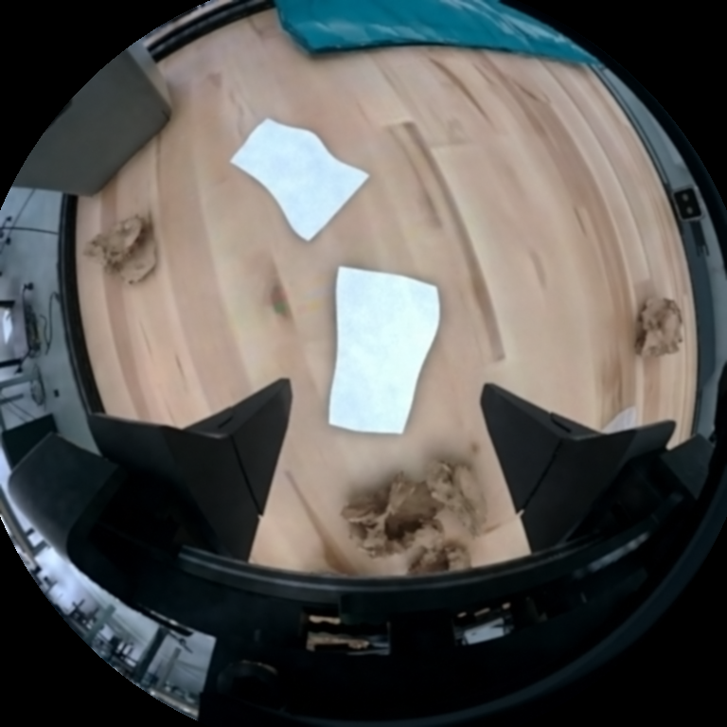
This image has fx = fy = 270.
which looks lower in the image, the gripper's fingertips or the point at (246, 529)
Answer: the point at (246, 529)
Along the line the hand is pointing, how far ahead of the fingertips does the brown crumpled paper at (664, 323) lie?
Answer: 4.3 centimeters
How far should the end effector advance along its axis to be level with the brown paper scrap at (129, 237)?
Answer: 6.6 centimeters
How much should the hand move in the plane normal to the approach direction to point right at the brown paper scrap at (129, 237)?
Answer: left by 19.3 centimeters, then up by 9.1 centimeters
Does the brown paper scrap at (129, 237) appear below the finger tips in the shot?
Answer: no
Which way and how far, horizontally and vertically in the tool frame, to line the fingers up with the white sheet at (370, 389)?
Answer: left by 0.8 centimeters, then down by 2.9 centimeters
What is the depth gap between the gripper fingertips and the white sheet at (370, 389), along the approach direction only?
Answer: 5.6 centimeters
